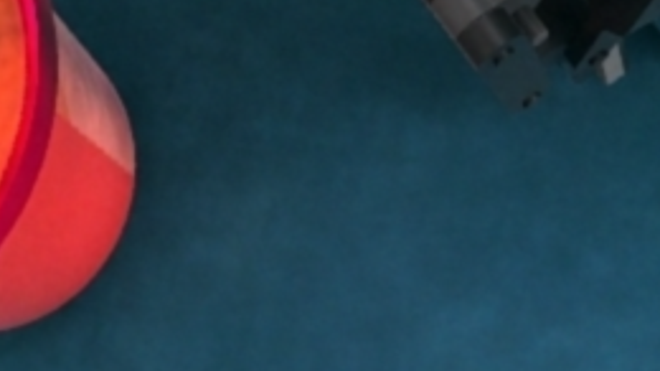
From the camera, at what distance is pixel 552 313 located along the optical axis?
1.613 feet

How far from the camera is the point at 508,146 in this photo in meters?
0.501

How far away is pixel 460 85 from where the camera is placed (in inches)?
19.92

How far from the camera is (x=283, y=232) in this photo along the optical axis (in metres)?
0.509

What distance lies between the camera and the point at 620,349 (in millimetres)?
487

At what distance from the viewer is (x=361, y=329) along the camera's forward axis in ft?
1.643

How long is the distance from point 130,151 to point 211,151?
0.021 m

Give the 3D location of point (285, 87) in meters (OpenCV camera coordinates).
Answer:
(-0.012, -0.026, 0.515)

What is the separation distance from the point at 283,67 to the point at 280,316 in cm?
6.7

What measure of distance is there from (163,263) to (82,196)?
5.5 centimetres

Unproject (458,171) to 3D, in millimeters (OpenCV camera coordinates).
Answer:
(34, -4, 502)

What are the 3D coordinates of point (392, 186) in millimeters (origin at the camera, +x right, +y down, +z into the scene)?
(16, 0, 505)

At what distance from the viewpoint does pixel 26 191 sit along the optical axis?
40.5cm

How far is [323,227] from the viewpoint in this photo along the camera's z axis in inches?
19.97

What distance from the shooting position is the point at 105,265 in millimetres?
517
